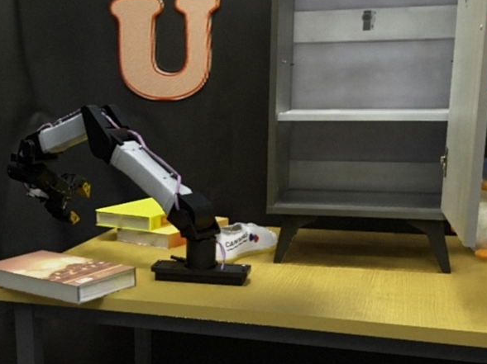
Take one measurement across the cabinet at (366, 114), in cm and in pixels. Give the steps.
Actual size ≈ 33.8 cm
Edge pixels: (277, 114), (448, 114)
Size in the image = 448 - 277 = 171 px
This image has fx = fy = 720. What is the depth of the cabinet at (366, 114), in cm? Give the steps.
Depth = focal length × actual size / size in the image = 720 × 33.8 / 171 = 142.3 cm
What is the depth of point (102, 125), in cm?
155.3
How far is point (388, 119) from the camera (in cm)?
147.3
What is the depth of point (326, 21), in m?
1.73
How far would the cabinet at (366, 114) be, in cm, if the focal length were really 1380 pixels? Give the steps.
Depth = focal length × actual size / size in the image = 1380 × 33.8 / 171 = 272.8 cm
